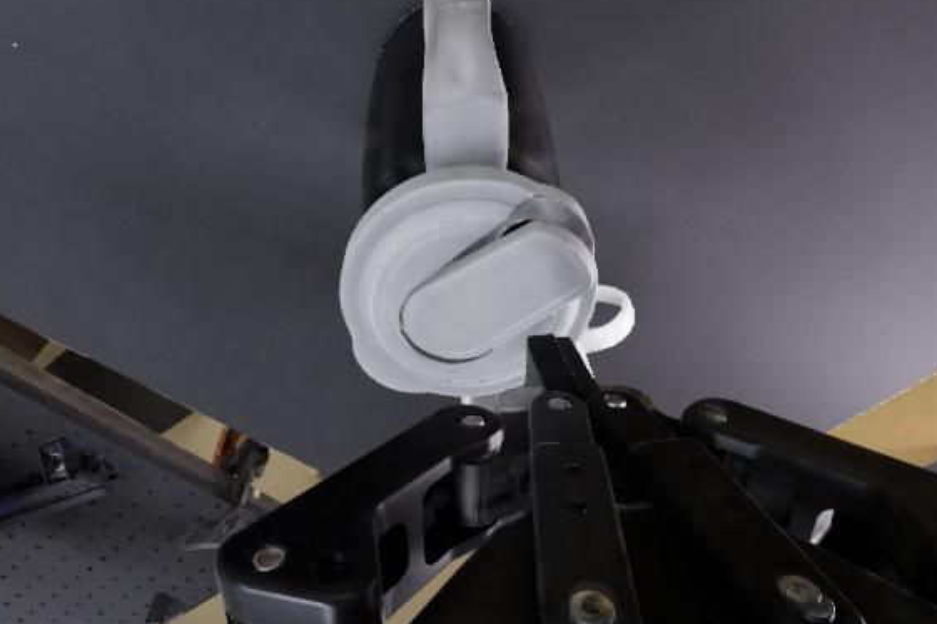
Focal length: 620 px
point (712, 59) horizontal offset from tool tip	right 0.14 m
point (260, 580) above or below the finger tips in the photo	below
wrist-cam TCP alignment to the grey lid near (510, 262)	left 0.01 m / up 0.02 m
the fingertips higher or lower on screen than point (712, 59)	lower
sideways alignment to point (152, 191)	left 0.22 m
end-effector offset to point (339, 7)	left 0.08 m / up 0.11 m / forward 0.26 m
